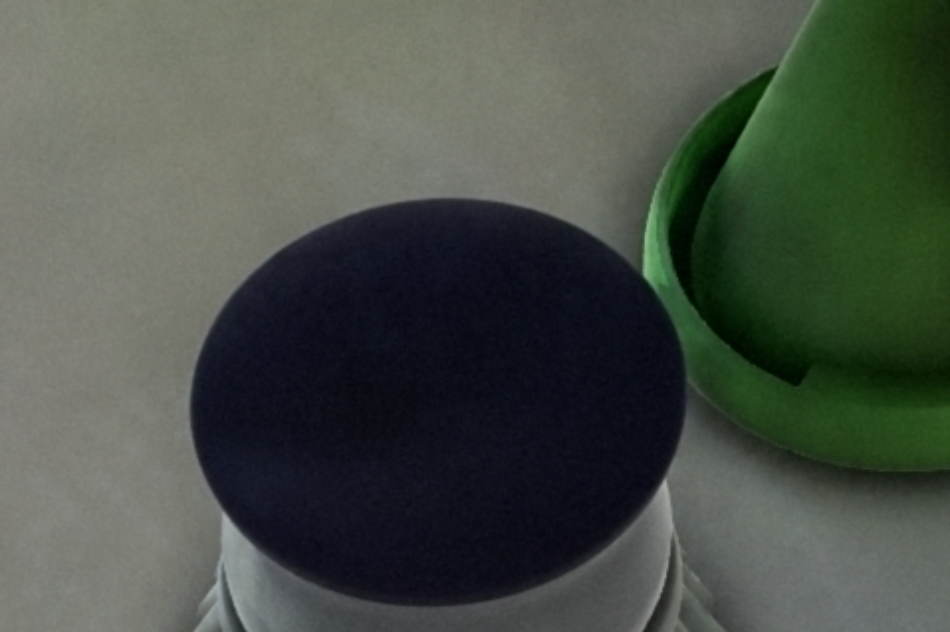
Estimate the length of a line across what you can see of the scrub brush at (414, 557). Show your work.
True size: about 5.8 cm
Edges: (220, 557), (685, 557)
Size in the image = 685 - 220 = 465 px
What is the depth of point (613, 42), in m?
0.57
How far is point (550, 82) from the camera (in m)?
0.57
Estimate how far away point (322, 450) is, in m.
0.44
